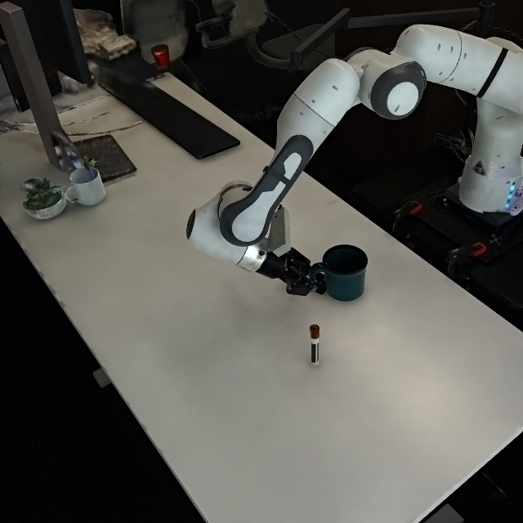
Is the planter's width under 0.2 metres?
yes
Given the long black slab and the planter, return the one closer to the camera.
the planter
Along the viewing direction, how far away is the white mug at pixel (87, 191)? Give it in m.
1.80 metres
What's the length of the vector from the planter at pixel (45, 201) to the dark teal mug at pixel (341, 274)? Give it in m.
0.91 metres
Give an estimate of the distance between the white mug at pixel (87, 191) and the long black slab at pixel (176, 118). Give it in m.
0.51 metres
